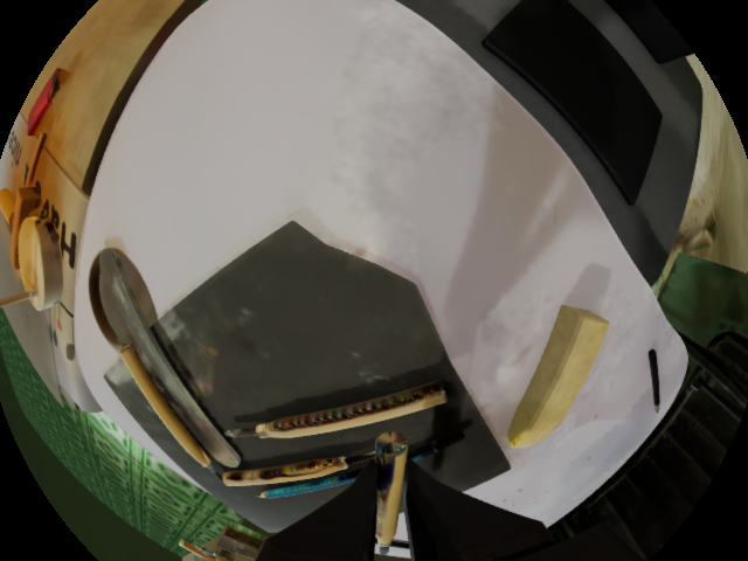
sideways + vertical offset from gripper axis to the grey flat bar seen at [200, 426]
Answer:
12.5 cm left; 1.7 cm down
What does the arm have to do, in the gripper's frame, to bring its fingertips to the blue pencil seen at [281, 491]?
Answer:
7.8 cm left; 7.8 cm down; 5.7 cm forward
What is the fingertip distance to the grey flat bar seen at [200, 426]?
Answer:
Around 13.3 cm
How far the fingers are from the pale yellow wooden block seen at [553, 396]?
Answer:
Around 9.8 cm
